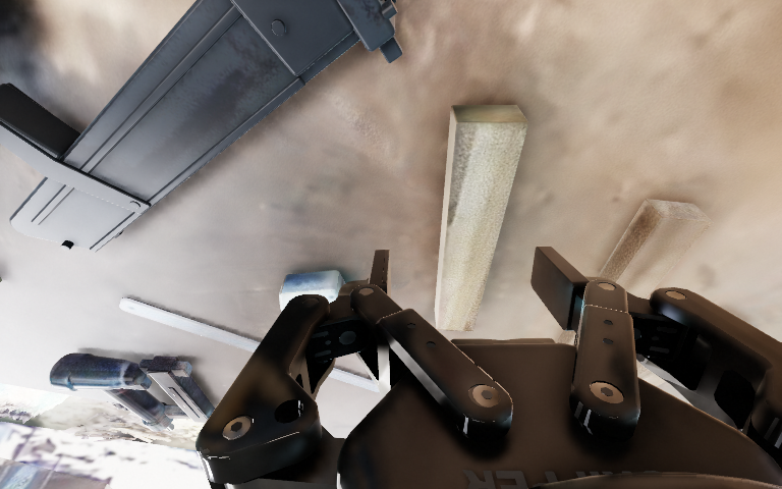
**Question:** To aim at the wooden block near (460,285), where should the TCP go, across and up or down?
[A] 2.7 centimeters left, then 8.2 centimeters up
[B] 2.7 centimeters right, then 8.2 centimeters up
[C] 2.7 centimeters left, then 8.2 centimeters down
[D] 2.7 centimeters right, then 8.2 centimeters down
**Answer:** [D] 2.7 centimeters right, then 8.2 centimeters down

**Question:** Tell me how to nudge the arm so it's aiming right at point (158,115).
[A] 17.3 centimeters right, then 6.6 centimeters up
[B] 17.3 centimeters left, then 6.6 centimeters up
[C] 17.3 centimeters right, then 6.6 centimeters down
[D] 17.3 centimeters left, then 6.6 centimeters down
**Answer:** [B] 17.3 centimeters left, then 6.6 centimeters up

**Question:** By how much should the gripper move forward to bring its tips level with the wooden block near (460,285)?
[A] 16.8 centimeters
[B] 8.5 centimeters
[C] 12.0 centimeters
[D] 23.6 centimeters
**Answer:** [C] 12.0 centimeters

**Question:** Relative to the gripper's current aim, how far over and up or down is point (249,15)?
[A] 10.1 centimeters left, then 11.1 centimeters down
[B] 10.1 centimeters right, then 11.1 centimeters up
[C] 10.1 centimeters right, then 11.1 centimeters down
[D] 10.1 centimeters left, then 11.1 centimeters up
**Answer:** [D] 10.1 centimeters left, then 11.1 centimeters up

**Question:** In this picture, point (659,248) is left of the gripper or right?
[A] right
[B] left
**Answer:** [A] right

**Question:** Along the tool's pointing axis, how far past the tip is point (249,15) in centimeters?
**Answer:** 3.1 centimeters

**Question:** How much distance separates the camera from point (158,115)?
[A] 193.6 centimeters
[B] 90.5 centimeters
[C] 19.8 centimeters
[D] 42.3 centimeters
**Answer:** [C] 19.8 centimeters

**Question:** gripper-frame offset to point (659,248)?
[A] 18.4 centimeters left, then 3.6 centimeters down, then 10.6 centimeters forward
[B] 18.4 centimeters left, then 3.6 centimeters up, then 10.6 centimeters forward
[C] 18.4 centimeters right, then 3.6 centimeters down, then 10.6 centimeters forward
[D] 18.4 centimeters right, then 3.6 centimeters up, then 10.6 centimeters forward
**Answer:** [C] 18.4 centimeters right, then 3.6 centimeters down, then 10.6 centimeters forward

